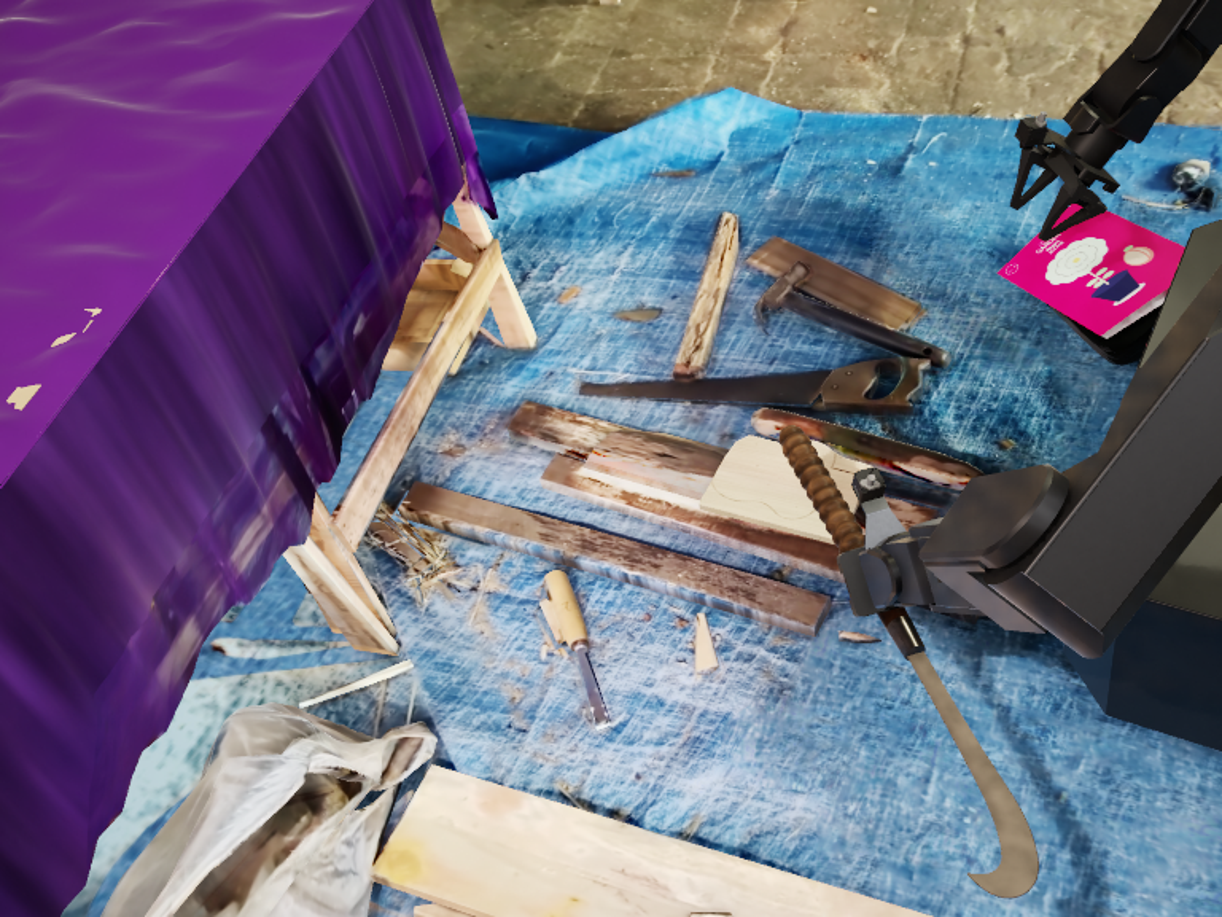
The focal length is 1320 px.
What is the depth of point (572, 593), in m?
1.635
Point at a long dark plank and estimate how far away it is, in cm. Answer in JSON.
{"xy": [459, 518], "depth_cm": 176.8}
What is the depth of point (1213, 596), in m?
1.201
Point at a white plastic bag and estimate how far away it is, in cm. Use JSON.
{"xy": [272, 792], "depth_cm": 130.1}
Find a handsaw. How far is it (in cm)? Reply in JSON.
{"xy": [855, 394], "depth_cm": 178.0}
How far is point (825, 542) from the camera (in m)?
1.619
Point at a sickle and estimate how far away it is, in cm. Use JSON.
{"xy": [1014, 860], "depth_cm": 115.2}
